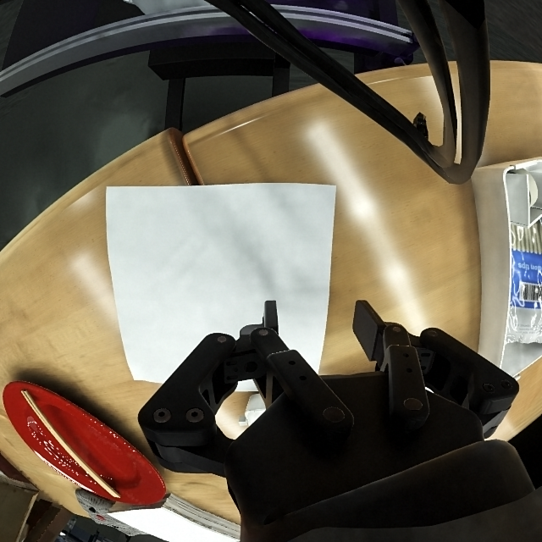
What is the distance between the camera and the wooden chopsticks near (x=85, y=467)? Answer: 9.3 in
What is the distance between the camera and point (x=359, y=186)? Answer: 6.6 in
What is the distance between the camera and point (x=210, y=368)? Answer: 3.7 in
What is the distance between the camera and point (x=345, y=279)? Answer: 7.3 in
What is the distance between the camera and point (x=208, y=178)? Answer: 6.4 in
